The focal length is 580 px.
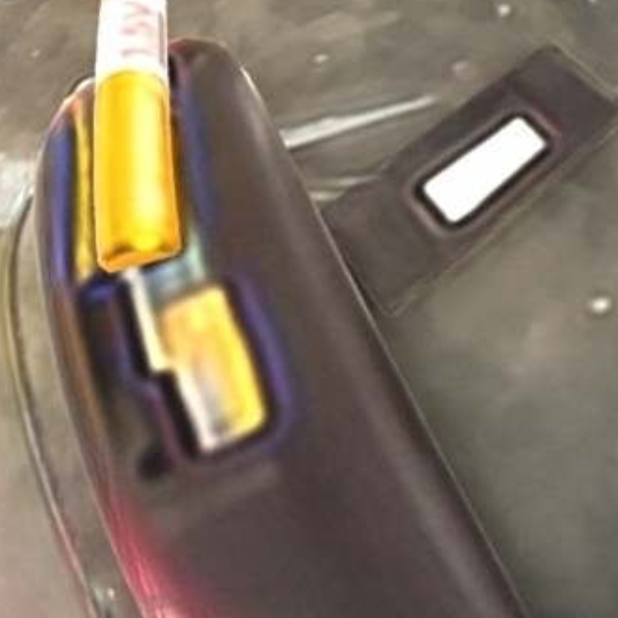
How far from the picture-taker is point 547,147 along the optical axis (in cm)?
8.1

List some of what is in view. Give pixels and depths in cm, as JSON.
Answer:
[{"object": "yellow battery", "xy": [151, 211], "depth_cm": 6.3}, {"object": "dark elongated battery holder", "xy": [218, 414], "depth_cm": 6.1}, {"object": "dark rectangular strip", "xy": [513, 149], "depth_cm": 8.3}]

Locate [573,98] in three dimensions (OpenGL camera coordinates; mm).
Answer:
(43, 34, -83)

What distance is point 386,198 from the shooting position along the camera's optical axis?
3.35 inches

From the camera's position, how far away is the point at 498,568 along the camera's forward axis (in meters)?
0.057

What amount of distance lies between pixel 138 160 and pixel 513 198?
5.3 centimetres

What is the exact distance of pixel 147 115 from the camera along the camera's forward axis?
0.067 meters

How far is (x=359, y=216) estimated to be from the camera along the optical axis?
3.35 inches

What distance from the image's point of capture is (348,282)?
2.67 inches

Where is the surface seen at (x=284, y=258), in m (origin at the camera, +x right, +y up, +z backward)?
(-0.003, 0.006, -0.064)

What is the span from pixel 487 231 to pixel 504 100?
0.078ft

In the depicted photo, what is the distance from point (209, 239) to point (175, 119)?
0.018m

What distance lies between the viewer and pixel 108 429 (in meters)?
0.063

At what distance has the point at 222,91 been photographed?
7.3cm

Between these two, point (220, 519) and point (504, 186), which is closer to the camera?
point (220, 519)

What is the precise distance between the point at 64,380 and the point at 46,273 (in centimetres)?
1.4

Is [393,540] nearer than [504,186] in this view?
Yes
